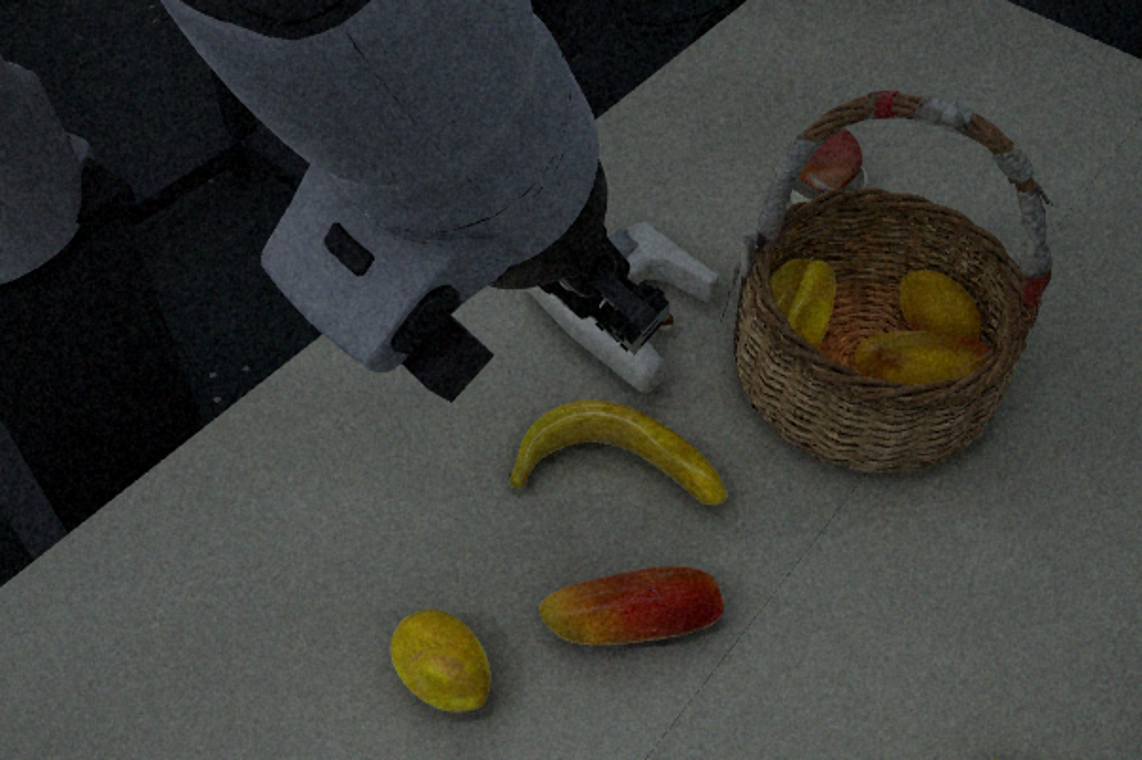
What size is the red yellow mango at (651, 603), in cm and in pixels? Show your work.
Real size: about 11.7 cm
Edge pixels: (543, 619), (722, 593)
Size in pixels = sqrt((722 - 543)^2 + (619 - 593)^2) = 181 px
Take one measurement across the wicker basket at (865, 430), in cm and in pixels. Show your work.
Real size: about 20.8 cm
Edge pixels: (758, 217), (1026, 347)
Size in pixels = sqrt((1026 - 758)^2 + (347 - 217)^2) = 298 px
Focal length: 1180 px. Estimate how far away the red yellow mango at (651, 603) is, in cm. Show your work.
Distance from the camera = focal length * real size / size in pixels = 1180 * 11.7 / 181 = 76.3 cm
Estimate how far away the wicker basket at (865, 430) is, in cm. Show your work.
Distance from the camera = focal length * real size / size in pixels = 1180 * 20.8 / 298 = 82.4 cm
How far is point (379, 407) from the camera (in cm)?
87.8
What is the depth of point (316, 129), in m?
0.317
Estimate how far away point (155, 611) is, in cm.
76.7
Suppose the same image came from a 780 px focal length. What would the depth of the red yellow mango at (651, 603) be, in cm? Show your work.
Distance from the camera = focal length * real size / size in pixels = 780 * 11.7 / 181 = 50.4 cm
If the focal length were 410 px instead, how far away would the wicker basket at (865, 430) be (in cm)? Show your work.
Distance from the camera = focal length * real size / size in pixels = 410 * 20.8 / 298 = 28.6 cm
